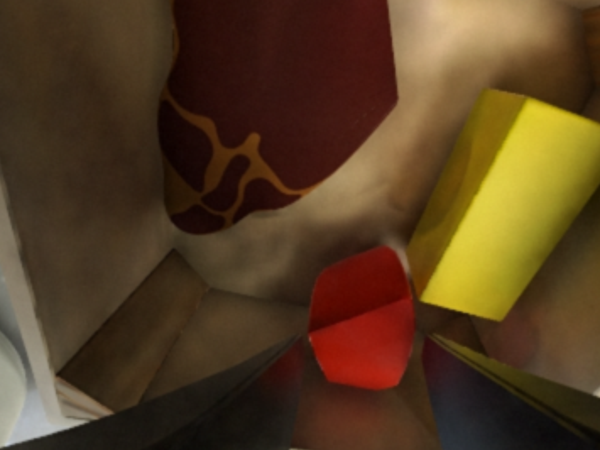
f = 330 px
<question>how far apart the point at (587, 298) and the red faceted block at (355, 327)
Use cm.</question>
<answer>Best guess: 6.1 centimeters.</answer>
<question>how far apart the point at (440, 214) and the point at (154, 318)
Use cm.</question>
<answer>Best guess: 9.6 centimeters.</answer>
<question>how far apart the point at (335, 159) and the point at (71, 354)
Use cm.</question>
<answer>Best guess: 8.3 centimeters.</answer>
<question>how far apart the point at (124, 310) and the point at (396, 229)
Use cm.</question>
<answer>Best guess: 9.0 centimeters.</answer>
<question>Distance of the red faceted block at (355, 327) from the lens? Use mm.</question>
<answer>Depth: 90 millimeters.</answer>
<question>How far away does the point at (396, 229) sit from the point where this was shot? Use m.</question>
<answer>The depth is 0.117 meters.</answer>
